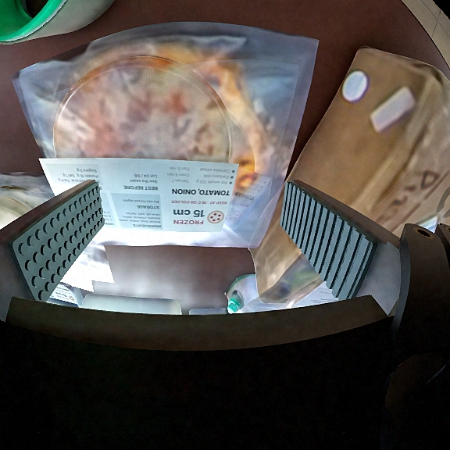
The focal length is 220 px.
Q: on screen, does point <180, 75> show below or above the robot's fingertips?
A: above
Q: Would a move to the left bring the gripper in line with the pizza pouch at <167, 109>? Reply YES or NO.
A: YES
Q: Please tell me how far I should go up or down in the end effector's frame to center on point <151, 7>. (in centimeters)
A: up: 12.1 centimetres
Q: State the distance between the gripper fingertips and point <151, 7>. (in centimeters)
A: roughly 12.7 centimetres
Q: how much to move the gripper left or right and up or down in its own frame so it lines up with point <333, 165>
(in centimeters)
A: right: 9.9 centimetres, then up: 1.5 centimetres
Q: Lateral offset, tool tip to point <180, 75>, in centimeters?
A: left: 0.7 centimetres
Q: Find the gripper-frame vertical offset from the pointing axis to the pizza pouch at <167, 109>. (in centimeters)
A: up: 4.5 centimetres
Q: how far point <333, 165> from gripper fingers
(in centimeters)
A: roughly 10.3 centimetres
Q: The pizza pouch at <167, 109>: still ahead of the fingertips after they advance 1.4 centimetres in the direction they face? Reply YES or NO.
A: YES
